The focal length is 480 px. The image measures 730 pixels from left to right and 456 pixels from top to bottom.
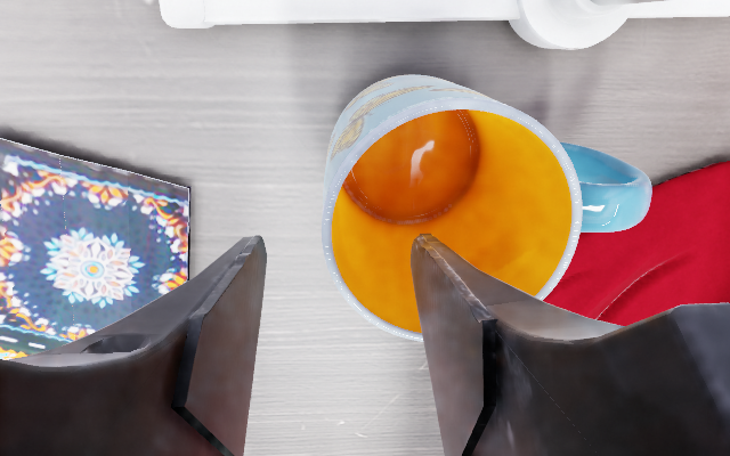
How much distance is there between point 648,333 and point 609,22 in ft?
0.718

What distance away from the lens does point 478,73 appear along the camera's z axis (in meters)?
0.249

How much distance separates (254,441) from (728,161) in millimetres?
342

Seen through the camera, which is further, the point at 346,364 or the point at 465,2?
the point at 346,364

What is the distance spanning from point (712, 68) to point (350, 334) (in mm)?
252

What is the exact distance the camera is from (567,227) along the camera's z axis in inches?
6.34

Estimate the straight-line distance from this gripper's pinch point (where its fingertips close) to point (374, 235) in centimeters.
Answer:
9.7

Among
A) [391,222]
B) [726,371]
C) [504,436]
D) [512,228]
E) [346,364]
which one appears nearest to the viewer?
[726,371]

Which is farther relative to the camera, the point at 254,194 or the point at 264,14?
the point at 254,194

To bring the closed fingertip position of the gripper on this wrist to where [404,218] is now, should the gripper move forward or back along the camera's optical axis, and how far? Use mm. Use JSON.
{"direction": "forward", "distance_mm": 124}

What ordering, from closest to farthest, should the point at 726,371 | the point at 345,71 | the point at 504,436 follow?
the point at 726,371
the point at 504,436
the point at 345,71

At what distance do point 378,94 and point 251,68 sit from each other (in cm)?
8.4

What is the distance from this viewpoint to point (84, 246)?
263mm

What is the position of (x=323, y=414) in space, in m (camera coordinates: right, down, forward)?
(-0.028, 0.128, 0.328)

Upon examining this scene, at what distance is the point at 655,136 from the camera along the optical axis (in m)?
0.267

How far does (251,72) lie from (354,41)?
54mm

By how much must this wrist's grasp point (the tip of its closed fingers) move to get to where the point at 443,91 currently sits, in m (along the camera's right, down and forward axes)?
(0.034, -0.045, 0.012)

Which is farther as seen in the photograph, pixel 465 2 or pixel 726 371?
pixel 465 2

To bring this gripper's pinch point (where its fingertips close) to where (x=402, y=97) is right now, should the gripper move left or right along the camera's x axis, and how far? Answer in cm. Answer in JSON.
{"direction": "right", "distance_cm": 2.1}

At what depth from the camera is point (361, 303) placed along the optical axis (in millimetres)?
165

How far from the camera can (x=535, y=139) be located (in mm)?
156

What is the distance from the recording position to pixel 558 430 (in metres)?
0.061

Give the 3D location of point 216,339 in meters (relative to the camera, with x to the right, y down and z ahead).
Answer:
(-0.030, 0.022, 0.095)

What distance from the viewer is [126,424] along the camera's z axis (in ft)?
0.204

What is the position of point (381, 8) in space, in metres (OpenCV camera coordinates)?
(0.007, -0.097, 0.213)

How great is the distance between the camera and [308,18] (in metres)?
0.213

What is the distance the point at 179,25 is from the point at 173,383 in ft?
0.597
